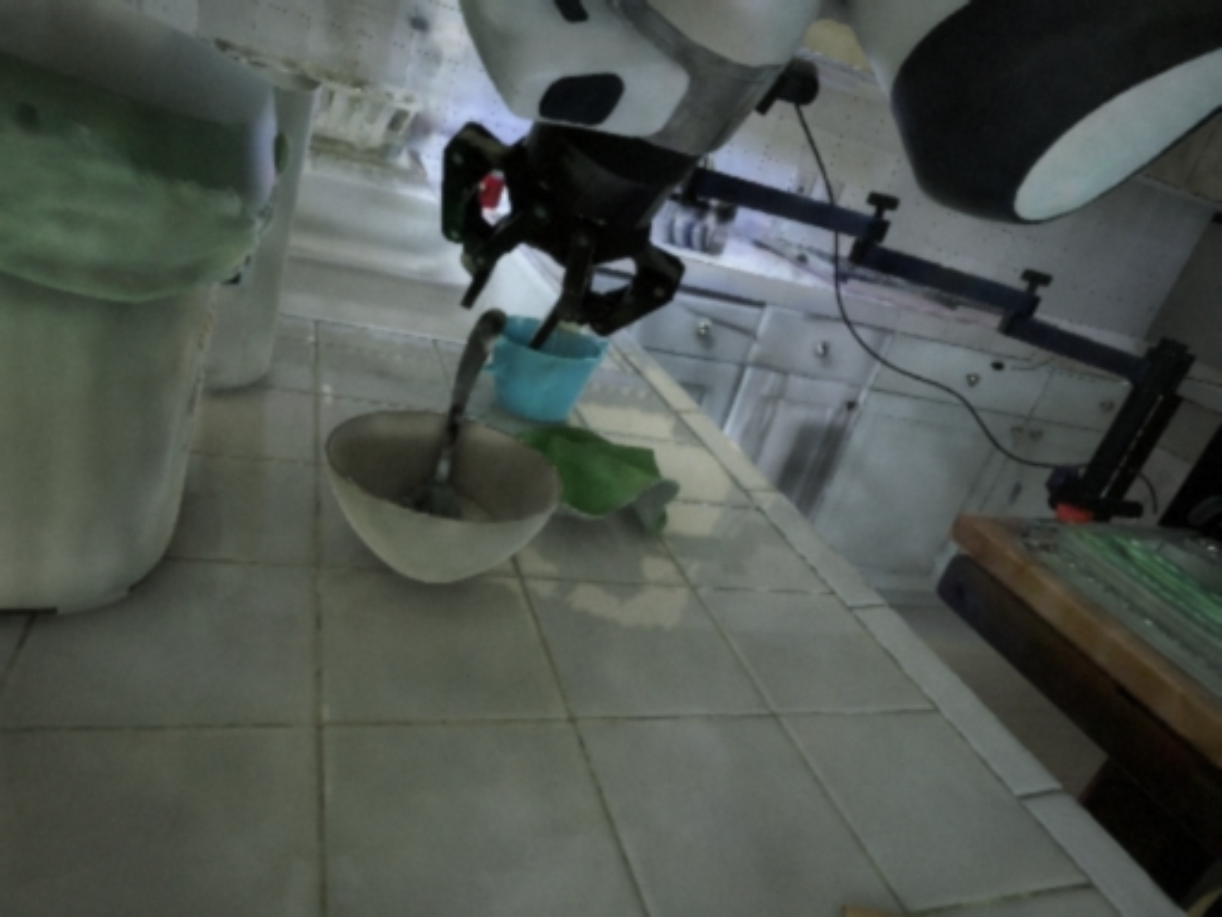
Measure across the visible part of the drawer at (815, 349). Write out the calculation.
Actual span ≈ 14.9 cm
Edge pixels: (810, 377), (822, 315)
Apparent span = sqrt((822 - 810)^2 + (377 - 315)^2) = 63 px
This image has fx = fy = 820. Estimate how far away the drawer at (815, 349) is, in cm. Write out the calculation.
Depth = focal length * actual span / apparent span = 820 * 14.9 / 63 = 193.9 cm
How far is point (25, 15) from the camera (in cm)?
25.4
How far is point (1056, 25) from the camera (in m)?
0.250
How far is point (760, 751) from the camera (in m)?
0.392
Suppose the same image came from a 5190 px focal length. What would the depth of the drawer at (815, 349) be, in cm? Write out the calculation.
Depth = focal length * actual span / apparent span = 5190 * 14.9 / 63 = 1227.5 cm
